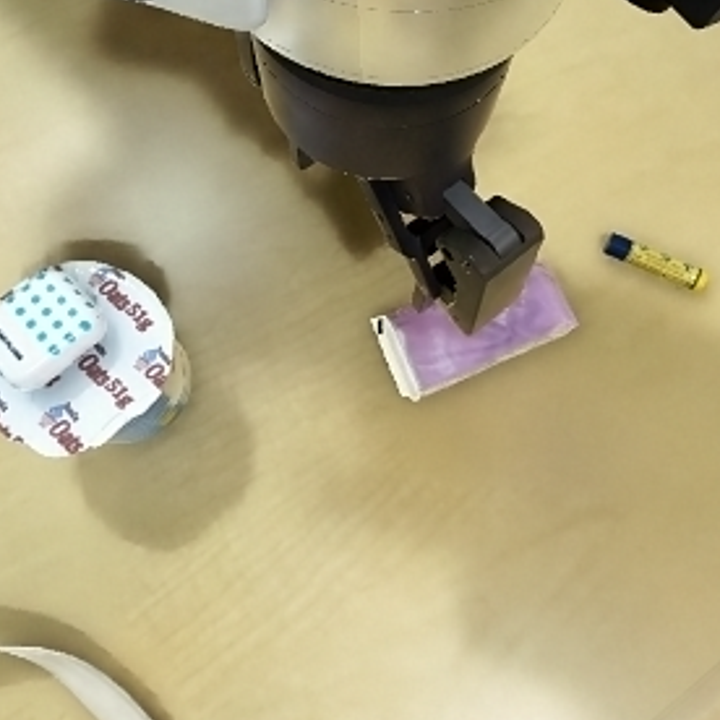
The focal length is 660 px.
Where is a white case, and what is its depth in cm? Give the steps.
Location: (56, 330)
Edges: (10, 295), (68, 365)
Size in pixels = sqrt((68 - 10)**2 + (365 - 295)**2) = 91 px
Real size ~ 4.3 cm
Distance from the camera = focal length * real size / size in pixels = 660 * 4.3 / 91 = 31.2 cm
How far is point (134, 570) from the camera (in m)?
0.376
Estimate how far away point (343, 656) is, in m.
0.369
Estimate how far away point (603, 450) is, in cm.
41.4
